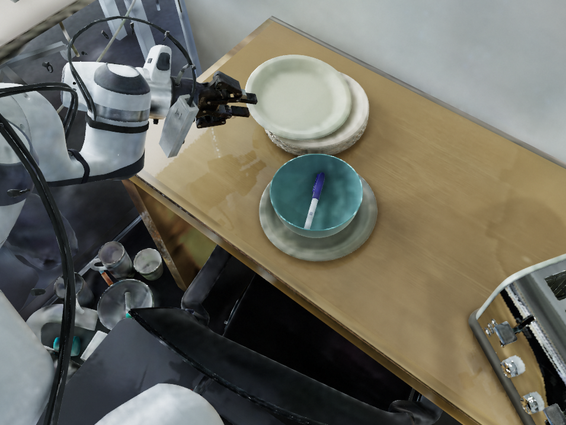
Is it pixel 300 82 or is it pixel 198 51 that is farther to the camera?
pixel 198 51

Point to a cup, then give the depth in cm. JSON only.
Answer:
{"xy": [146, 257], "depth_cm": 190.4}

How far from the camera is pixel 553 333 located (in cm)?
74.6

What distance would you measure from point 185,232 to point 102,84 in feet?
2.28

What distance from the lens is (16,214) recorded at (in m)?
0.54

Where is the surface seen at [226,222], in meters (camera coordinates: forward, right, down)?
(1.066, -0.109, 0.019)

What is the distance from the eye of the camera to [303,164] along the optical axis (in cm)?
106.1

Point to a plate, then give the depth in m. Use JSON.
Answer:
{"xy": [282, 105], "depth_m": 1.149}

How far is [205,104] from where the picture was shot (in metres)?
1.05

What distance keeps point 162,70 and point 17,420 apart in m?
0.68

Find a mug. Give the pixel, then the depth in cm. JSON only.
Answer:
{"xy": [111, 253], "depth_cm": 186.2}

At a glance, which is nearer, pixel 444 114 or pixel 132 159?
pixel 132 159

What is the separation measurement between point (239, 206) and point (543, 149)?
645mm

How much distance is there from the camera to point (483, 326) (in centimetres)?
88.6

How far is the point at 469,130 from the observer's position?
115.0 centimetres

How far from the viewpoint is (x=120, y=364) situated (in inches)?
34.50

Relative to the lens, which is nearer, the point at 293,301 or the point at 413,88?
the point at 413,88

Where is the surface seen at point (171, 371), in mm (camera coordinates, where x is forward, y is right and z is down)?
(865, -175, 250)

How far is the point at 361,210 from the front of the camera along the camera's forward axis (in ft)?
3.46

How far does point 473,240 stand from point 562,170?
0.823 ft
